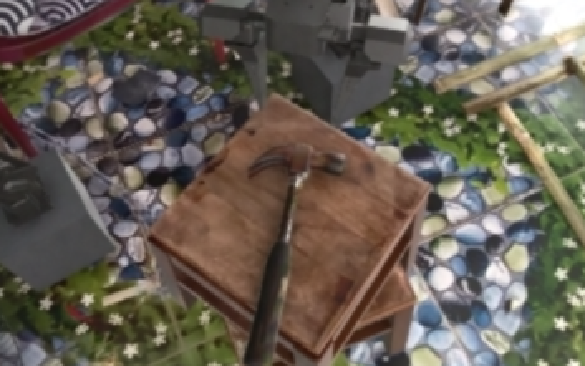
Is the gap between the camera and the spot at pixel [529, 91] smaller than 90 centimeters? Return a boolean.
False
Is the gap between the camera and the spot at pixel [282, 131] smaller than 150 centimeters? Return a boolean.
True
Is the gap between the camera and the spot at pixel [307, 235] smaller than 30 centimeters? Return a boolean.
False
